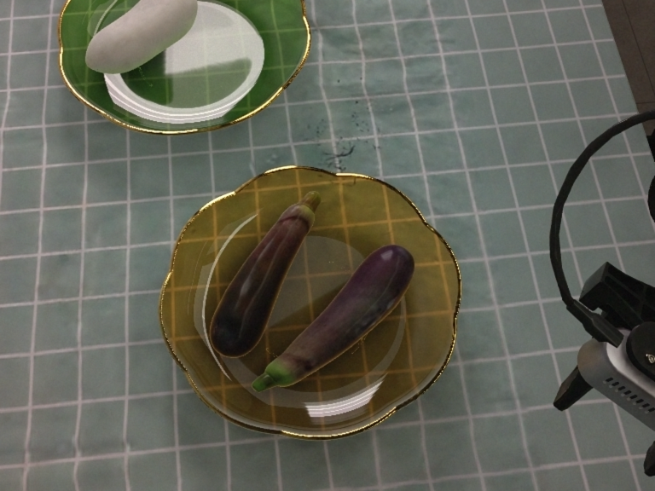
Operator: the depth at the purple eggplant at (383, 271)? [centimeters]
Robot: 72.2
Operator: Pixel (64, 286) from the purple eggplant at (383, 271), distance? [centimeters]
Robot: 28.0
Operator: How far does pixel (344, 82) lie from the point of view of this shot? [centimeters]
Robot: 88.4
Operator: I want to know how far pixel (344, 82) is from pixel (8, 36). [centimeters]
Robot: 34.9
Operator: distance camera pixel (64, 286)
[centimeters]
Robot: 77.5
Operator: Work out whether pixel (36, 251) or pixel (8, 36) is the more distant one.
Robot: pixel (8, 36)
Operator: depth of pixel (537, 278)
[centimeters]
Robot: 78.0
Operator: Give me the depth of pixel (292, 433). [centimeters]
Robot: 67.4
